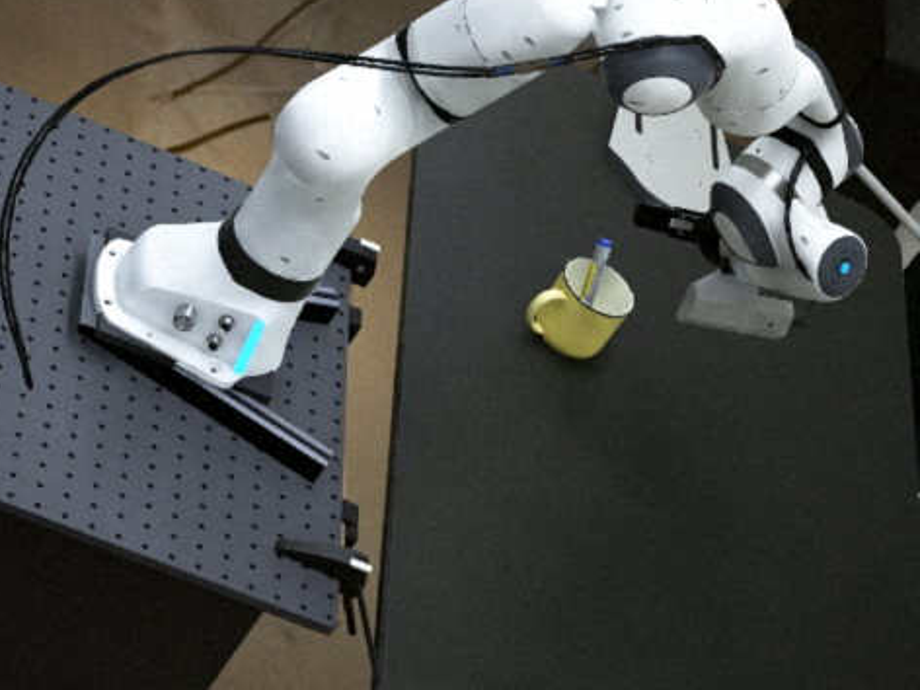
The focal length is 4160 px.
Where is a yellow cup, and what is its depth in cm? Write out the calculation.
Position in the image: (558, 318)
Endpoints: (549, 343), (615, 271)
Apparent size = sqrt((615 - 549)^2 + (343 - 271)^2) = 98 px
Physical size: about 11.9 cm
Depth = focal length * physical size / apparent size = 4160 * 11.9 / 98 = 505.1 cm
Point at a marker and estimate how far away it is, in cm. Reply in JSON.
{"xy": [589, 297], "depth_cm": 483.1}
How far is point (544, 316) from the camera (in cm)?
482.7
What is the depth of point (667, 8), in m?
4.051
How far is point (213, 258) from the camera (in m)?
4.356
